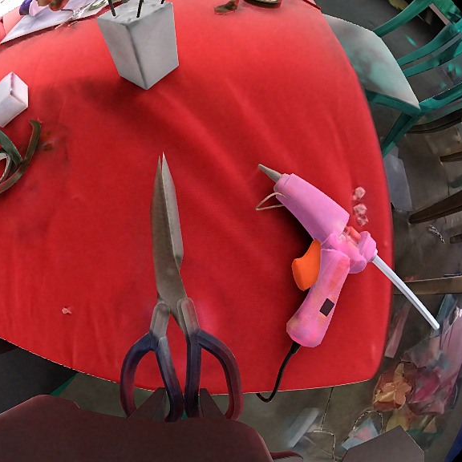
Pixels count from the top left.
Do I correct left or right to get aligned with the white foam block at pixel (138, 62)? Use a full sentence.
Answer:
Relative to my fingers, the white foam block at pixel (138, 62) is on my left.
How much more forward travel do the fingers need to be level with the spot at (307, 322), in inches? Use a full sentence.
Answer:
The approach-axis offset between the TCP and the spot at (307, 322) is 1.3 inches.
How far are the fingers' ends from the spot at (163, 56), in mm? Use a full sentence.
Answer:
Measured at the fingertips, my distance to the spot at (163, 56) is 277 millimetres.
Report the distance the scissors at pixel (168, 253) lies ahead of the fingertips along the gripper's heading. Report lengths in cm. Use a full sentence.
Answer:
The approach depth from the fingertips to the scissors at pixel (168, 253) is about 1.9 centimetres.
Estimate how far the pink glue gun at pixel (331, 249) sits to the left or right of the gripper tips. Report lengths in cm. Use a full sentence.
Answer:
Centering the tool tip on the pink glue gun at pixel (331, 249) calls for a sideways translation of 11.1 centimetres to the right.
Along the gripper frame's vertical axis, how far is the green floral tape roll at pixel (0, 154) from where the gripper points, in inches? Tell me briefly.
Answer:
Move 7.1 inches up.
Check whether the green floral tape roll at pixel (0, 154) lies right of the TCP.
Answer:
Nope
